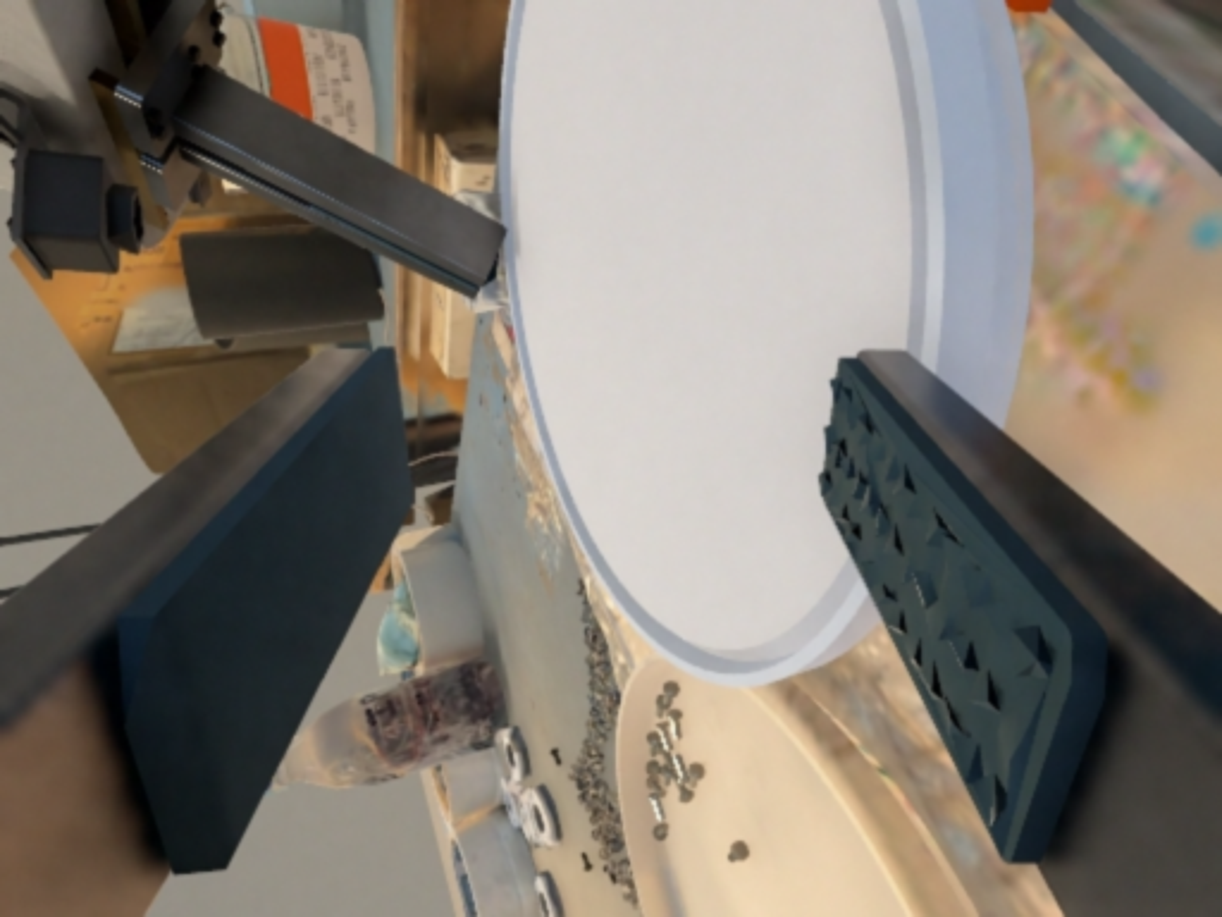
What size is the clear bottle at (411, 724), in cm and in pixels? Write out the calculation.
Physical size ~ 14.0 cm
Edges: (286, 765), (503, 695)
Size in pixels = sqrt((503 - 286)**2 + (765 - 695)**2) = 228 px
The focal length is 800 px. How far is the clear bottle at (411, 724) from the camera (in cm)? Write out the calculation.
Distance = focal length * physical size / size in pixels = 800 * 14.0 / 228 = 49.1 cm
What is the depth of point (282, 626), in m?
0.061
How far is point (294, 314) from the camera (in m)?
0.673
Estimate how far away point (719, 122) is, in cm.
12.9
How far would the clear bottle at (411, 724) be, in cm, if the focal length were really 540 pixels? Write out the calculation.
Distance = focal length * physical size / size in pixels = 540 * 14.0 / 228 = 33.2 cm
